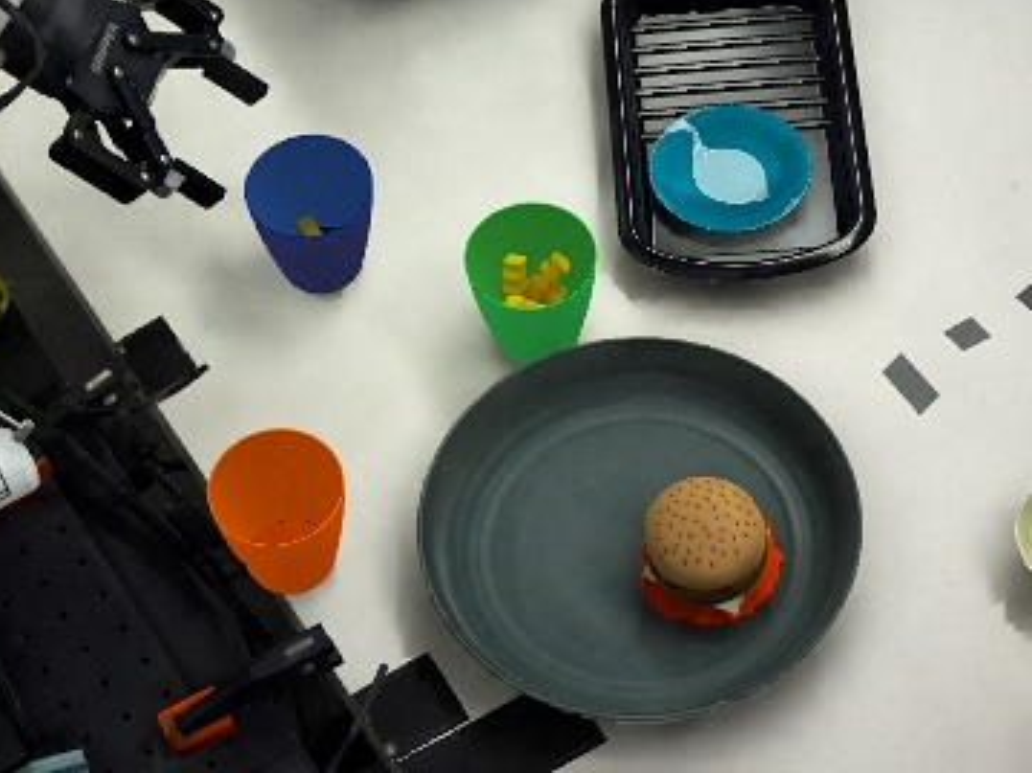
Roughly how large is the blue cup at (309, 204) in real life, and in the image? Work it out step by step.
Real size ~ 9.7 cm
Edges: (309, 135), (309, 293)
Size in pixels = 293 - 135 = 158 px
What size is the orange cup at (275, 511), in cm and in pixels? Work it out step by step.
Real size ~ 9.4 cm
Edges: (275, 428), (275, 591)
Size in pixels = 591 - 428 = 163 px
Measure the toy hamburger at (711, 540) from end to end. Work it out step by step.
Real size ~ 8.3 cm
Edges: (711, 477), (711, 626)
Size in pixels = 626 - 477 = 149 px
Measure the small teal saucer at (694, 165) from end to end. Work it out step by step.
Real size ~ 9.9 cm
Edges: (650, 168), (812, 168)
Size in pixels = 812 - 650 = 162 px
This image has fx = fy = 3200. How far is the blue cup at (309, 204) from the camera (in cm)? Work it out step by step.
Depth = focal length * real size / size in pixels = 3200 * 9.7 / 158 = 196.5 cm
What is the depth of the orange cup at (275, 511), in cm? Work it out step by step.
Depth = focal length * real size / size in pixels = 3200 * 9.4 / 163 = 184.5 cm
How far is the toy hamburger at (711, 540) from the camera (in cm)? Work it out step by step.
Depth = focal length * real size / size in pixels = 3200 * 8.3 / 149 = 178.3 cm
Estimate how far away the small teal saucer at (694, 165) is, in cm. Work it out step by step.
Depth = focal length * real size / size in pixels = 3200 * 9.9 / 162 = 195.6 cm
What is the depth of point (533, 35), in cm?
207.0
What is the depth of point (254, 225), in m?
2.006
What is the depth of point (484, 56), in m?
2.065
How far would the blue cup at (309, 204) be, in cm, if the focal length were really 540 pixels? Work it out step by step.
Depth = focal length * real size / size in pixels = 540 * 9.7 / 158 = 33.2 cm
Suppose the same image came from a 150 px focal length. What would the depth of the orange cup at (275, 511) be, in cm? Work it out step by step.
Depth = focal length * real size / size in pixels = 150 * 9.4 / 163 = 8.7 cm
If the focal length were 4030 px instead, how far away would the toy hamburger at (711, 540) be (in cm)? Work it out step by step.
Depth = focal length * real size / size in pixels = 4030 * 8.3 / 149 = 224.5 cm
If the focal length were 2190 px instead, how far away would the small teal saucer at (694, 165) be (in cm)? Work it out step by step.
Depth = focal length * real size / size in pixels = 2190 * 9.9 / 162 = 133.8 cm
